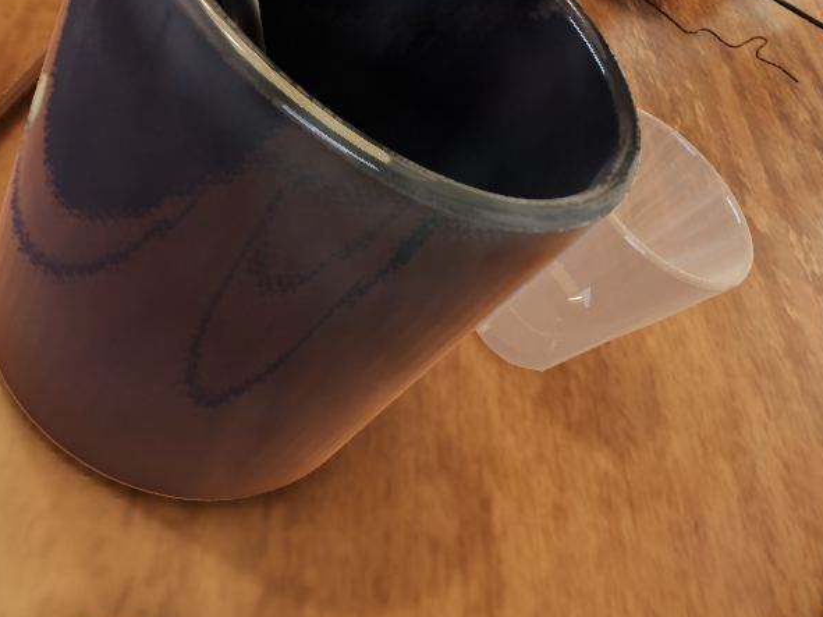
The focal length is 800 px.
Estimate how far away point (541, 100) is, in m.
0.140
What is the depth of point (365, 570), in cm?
16.3
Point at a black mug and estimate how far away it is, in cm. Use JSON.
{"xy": [236, 316], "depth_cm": 10.4}
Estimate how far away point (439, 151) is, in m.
0.162
